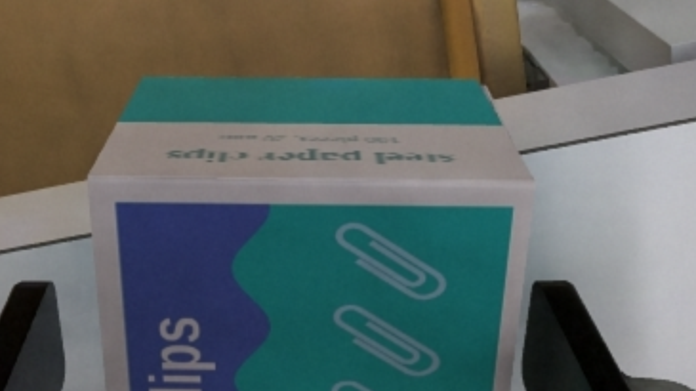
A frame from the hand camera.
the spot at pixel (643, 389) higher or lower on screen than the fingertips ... Lower.
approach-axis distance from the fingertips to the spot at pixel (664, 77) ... 2 inches.
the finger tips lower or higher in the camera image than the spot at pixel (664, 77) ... Lower.
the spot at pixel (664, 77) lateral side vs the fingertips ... Right.
